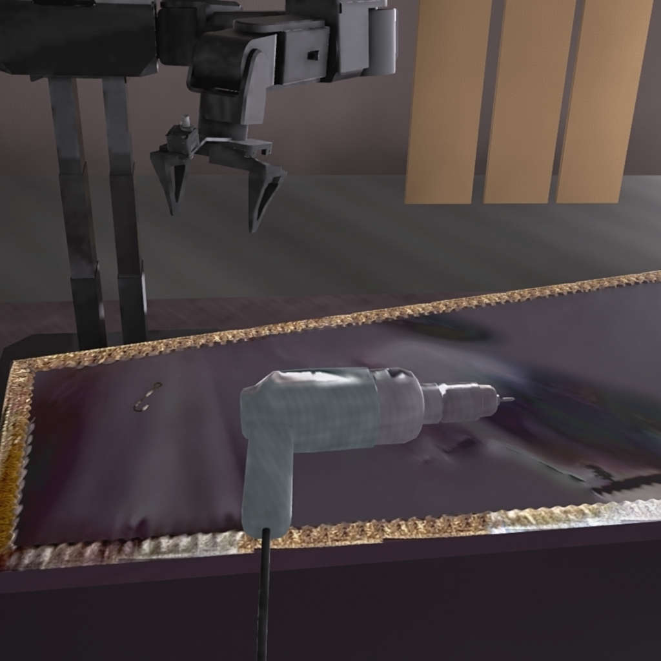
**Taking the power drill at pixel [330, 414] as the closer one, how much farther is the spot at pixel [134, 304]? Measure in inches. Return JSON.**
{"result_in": 39.2}

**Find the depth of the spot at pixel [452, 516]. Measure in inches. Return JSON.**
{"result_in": 27.6}

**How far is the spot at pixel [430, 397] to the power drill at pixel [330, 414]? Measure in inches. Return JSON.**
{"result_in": 4.0}

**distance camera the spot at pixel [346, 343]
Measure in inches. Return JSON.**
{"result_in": 36.3}

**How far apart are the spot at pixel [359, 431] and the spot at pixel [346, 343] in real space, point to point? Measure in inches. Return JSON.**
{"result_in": 7.8}

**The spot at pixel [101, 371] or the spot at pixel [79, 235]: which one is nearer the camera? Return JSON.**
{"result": "spot at pixel [101, 371]"}

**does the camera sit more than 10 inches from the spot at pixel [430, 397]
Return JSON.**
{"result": true}

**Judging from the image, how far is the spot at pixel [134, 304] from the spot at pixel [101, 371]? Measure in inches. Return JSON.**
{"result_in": 35.3}

